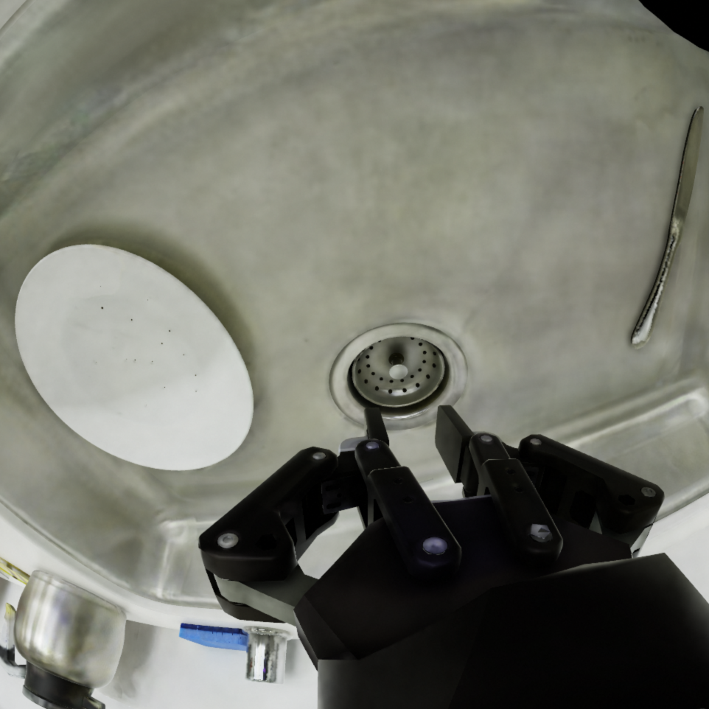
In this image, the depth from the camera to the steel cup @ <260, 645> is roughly 28.4 cm.
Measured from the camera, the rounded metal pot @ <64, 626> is 24.1 cm away.
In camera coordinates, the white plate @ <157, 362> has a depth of 26.4 cm.
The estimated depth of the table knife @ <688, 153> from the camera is 15.6 cm.
